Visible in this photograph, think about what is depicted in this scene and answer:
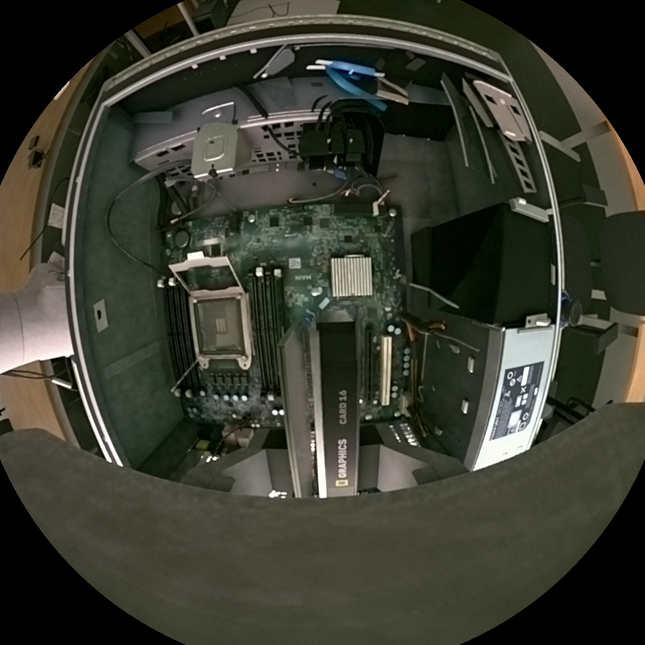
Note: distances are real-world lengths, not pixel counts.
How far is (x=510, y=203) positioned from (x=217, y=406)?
380mm

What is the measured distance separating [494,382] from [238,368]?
27.0cm

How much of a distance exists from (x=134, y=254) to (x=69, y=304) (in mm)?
111

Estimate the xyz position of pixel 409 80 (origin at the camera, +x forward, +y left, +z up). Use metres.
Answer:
(0.151, -0.092, 0.257)

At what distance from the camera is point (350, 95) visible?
0.16 m

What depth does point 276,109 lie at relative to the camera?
164 mm

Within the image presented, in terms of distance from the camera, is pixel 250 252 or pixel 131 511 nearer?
pixel 131 511

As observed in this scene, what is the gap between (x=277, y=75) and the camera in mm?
150

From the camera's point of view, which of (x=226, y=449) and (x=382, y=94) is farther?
(x=226, y=449)

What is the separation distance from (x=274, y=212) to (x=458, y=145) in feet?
0.85

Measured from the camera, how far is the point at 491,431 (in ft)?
0.46

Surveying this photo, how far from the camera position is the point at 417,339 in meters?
0.27

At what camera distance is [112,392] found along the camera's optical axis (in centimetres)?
17.0

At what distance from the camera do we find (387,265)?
26.6 cm

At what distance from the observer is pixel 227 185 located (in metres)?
0.26

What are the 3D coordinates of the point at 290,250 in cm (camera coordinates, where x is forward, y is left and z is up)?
(26.3, 3.6, 8.2)

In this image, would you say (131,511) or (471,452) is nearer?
(131,511)

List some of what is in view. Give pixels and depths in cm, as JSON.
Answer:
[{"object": "gpu", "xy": [338, 381], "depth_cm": 5.3}]
